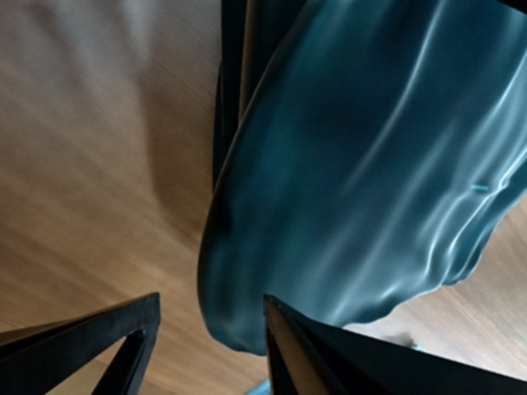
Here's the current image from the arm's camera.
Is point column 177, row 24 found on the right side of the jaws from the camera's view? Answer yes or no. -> No
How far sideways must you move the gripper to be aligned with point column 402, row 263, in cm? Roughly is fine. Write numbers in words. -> Thirteen centimetres to the right
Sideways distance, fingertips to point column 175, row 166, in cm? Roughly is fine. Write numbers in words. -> Five centimetres to the left
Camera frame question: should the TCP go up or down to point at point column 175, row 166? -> Up
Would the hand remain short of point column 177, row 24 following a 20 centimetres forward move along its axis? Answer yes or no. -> No
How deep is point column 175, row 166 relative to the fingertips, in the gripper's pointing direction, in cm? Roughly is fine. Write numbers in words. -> Eleven centimetres
